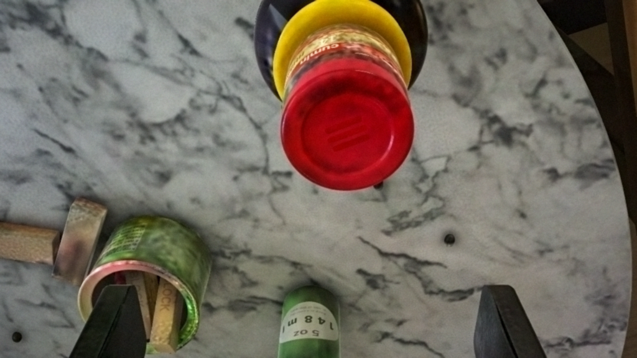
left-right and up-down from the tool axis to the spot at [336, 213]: right 17 millimeters and down 150 millimeters
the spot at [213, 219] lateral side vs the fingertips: left
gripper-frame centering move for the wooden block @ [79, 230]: left 181 millimeters and down 158 millimeters
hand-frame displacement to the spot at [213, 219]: left 81 millimeters, down 157 millimeters and forward 267 millimeters
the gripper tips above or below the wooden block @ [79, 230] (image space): below
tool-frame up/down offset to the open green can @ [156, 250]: down 157 millimeters
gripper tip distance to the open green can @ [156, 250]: 298 millimeters
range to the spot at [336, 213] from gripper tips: 306 millimeters
